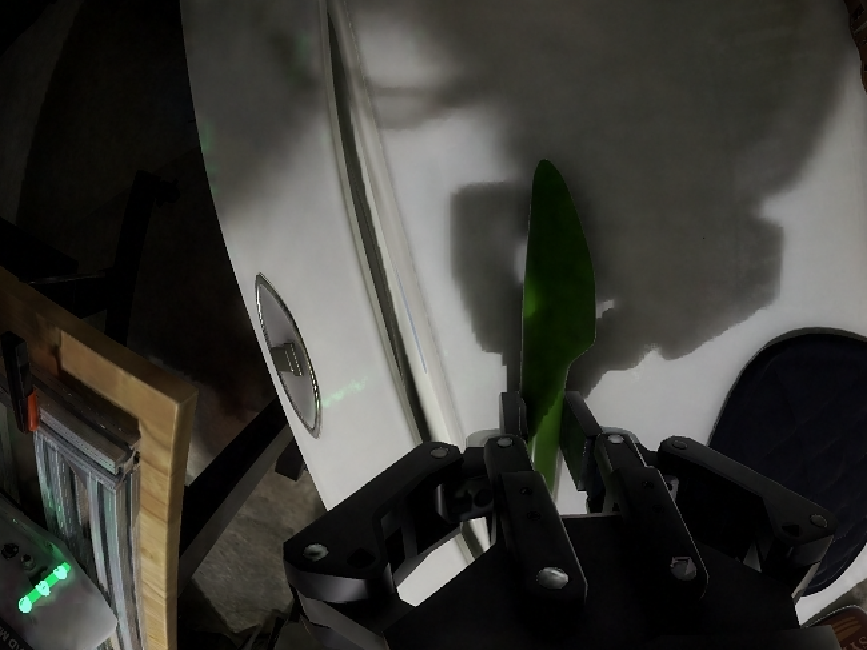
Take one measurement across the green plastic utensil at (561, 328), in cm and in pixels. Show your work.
Actual size ≈ 2.6 cm
Endpoints: (521, 327), (596, 329)
Size in the image = √((596 - 521)² + (329 - 327)²) = 75 px
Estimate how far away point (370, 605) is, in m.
0.079
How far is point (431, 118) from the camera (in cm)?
14.5
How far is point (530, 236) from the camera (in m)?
0.143
